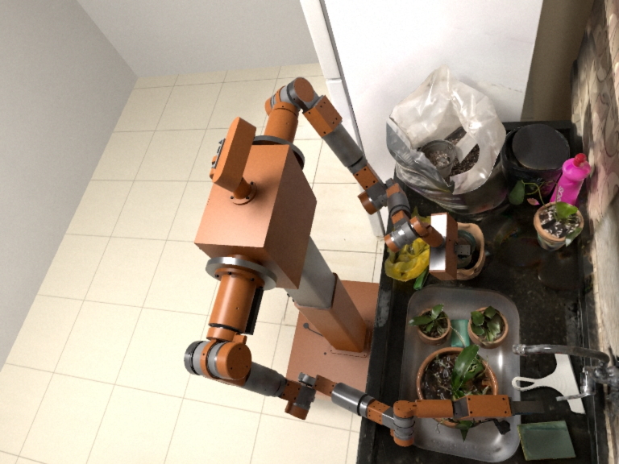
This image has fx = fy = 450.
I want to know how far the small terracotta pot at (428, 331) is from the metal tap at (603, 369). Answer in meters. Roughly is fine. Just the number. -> 0.5
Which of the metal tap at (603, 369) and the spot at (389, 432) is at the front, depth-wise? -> metal tap at (603, 369)
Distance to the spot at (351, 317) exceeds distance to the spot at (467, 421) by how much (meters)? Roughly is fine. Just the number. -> 0.6
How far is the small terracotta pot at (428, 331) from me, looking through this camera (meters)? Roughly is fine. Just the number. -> 1.3
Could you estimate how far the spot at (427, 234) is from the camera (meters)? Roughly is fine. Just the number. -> 1.1
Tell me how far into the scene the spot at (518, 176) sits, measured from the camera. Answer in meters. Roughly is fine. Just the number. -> 1.3
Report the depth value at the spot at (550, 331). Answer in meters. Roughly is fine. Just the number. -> 1.2
